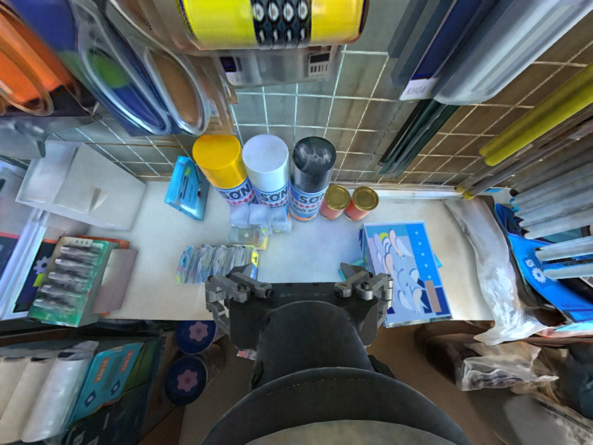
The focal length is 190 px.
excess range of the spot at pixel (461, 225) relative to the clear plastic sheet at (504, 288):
66 mm
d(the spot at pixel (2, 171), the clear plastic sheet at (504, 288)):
874 mm
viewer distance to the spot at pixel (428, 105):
238 mm
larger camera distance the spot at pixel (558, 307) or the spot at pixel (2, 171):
the spot at pixel (558, 307)
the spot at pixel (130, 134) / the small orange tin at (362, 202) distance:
377 mm
